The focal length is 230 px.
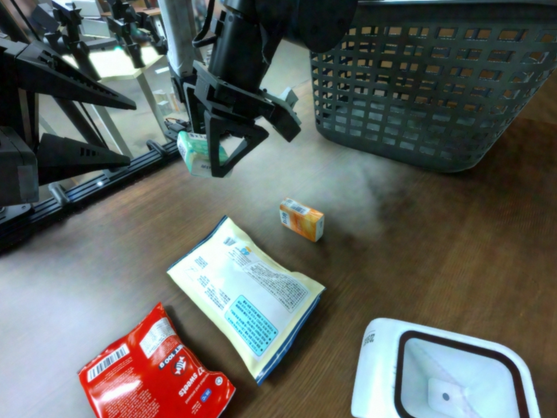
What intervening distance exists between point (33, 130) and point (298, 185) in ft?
1.249

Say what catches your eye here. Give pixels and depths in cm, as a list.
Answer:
- orange tissue pack (290, 214): 36.8 cm
- grey plastic basket (371, 120): 46.8 cm
- green tissue pack (195, 146): 28.0 cm
- red snack bag (191, 395): 23.3 cm

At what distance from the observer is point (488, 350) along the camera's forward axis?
18.9cm

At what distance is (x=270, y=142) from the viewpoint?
2.003 feet

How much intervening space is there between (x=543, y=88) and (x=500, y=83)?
0.407 metres

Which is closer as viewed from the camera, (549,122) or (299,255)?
(299,255)

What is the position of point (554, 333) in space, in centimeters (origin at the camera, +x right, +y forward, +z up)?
(32.0, 26.5, -14.4)

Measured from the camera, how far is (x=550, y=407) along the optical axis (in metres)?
0.222

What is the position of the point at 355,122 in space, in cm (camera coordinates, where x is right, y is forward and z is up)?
(19.6, 59.3, 21.9)

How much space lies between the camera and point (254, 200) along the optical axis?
0.460m

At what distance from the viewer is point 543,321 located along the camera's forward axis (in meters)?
0.275

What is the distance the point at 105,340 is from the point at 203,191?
0.964 feet

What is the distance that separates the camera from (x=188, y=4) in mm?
399

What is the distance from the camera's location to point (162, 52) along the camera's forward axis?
134.8 centimetres

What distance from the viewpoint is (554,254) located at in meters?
0.333

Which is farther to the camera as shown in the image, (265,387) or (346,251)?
(346,251)

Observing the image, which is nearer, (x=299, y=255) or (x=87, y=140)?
(x=299, y=255)

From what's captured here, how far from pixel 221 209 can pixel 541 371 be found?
1.554 feet
